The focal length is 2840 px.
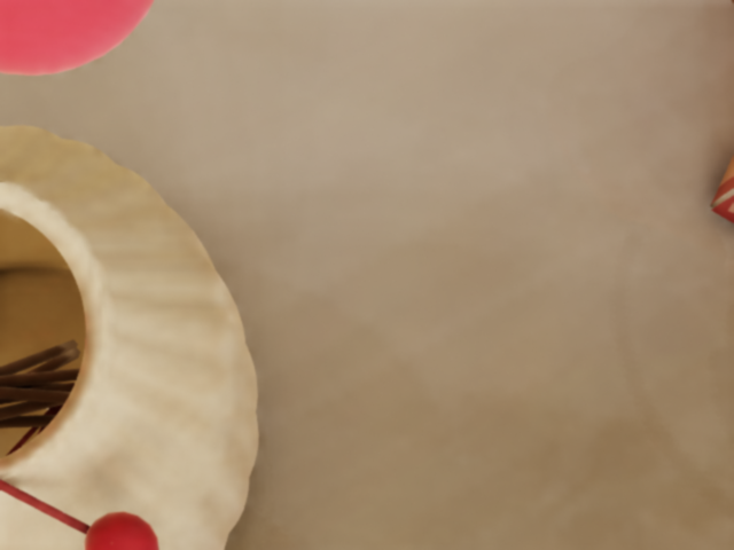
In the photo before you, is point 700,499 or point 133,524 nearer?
point 133,524

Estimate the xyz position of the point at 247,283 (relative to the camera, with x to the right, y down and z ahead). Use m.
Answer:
(-0.029, 0.002, 0.698)

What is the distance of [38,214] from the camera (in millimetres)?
548

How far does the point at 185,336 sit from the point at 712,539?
17.5 centimetres

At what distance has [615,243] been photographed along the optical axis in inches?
27.57

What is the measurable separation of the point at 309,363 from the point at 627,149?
0.314 feet

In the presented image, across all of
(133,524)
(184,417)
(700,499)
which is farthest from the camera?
(700,499)

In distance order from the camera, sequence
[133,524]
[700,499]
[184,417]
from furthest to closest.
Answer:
[700,499] → [184,417] → [133,524]

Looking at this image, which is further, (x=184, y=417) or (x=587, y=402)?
(x=587, y=402)

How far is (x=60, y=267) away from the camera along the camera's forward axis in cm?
69.0

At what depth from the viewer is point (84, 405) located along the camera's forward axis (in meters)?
0.539

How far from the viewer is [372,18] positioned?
2.338ft

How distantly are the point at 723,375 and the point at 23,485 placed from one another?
0.217 meters

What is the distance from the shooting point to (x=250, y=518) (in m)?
0.686

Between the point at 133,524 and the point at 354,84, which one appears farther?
the point at 354,84

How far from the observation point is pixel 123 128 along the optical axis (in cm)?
70.6

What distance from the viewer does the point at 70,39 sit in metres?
0.351

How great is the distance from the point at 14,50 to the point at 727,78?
1.256 feet

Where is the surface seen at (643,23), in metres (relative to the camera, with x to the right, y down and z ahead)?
(0.069, -0.063, 0.712)

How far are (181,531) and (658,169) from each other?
0.182 meters

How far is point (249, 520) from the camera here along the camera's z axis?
0.685 metres

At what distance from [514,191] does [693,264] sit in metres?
0.047

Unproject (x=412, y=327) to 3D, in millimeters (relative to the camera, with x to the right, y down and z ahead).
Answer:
(11, 13, 696)
